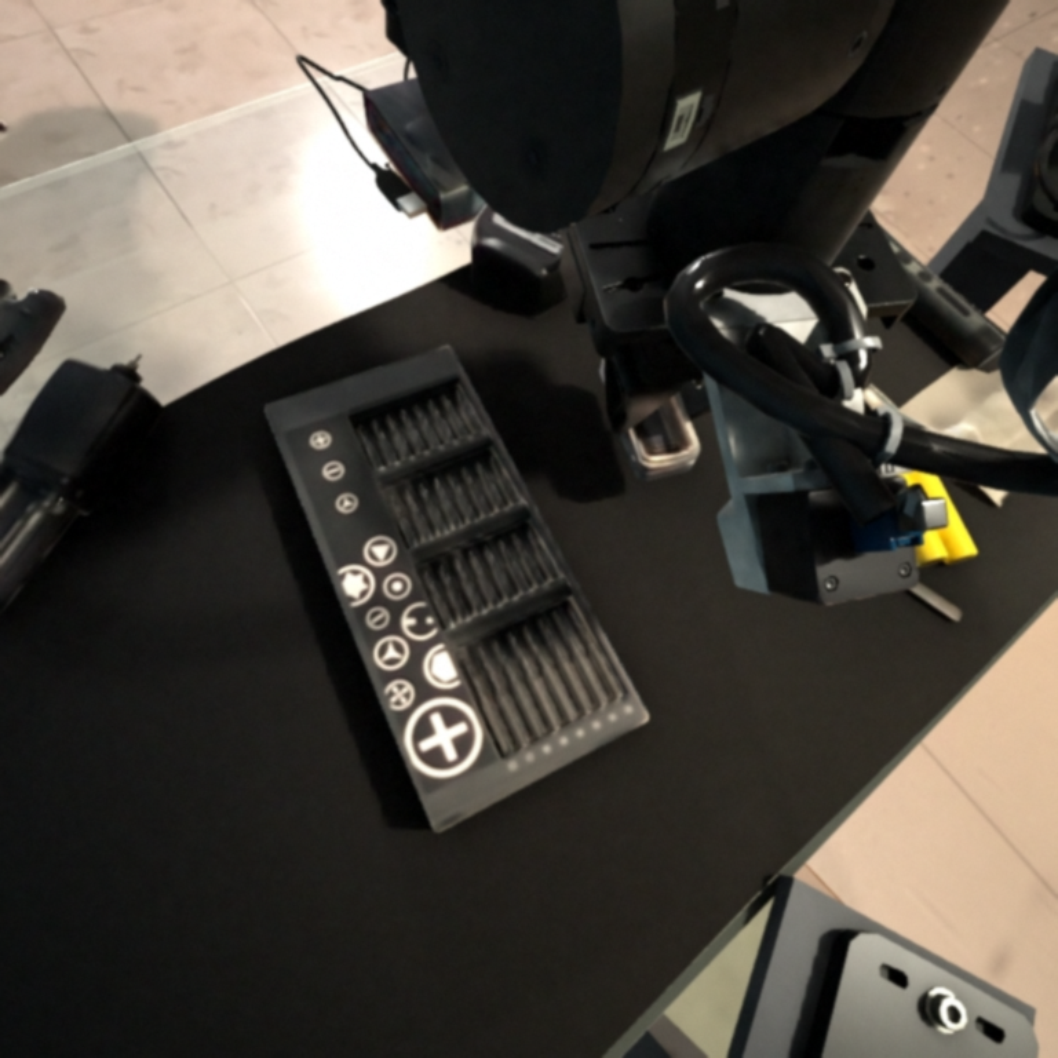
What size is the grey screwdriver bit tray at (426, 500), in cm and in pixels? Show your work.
Real span ≈ 19.3 cm
Edges: (344, 379), (543, 776)
Apparent span = sqrt((543 - 344)^2 + (776 - 379)^2) = 444 px
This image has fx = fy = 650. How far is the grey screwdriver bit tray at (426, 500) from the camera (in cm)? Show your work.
Depth = focal length * real span / apparent span = 650 * 19.3 / 444 = 28.3 cm
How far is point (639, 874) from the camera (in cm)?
25.3
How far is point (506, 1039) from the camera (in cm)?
22.8
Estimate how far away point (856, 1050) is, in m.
0.219
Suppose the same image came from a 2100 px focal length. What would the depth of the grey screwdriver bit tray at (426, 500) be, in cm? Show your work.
Depth = focal length * real span / apparent span = 2100 * 19.3 / 444 = 91.3 cm
